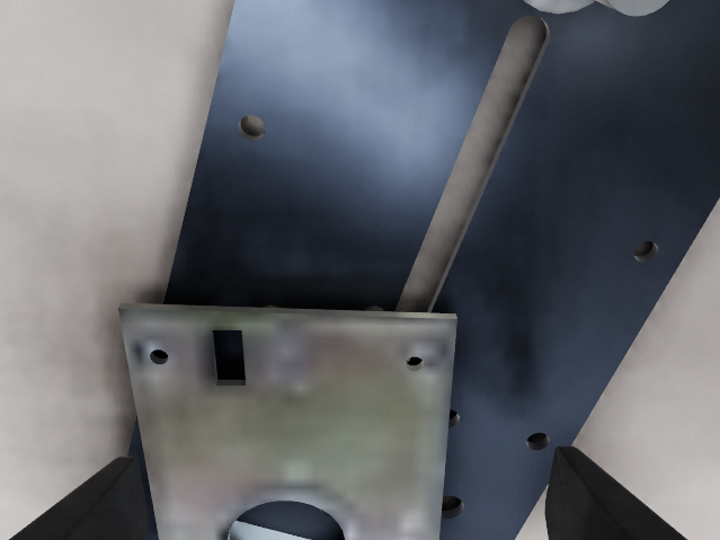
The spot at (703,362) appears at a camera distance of 0.123 m.
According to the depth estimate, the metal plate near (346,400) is 0.114 m from the camera.
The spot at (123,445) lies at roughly 0.130 m from the camera.
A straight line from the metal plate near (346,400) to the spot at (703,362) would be 0.062 m long.
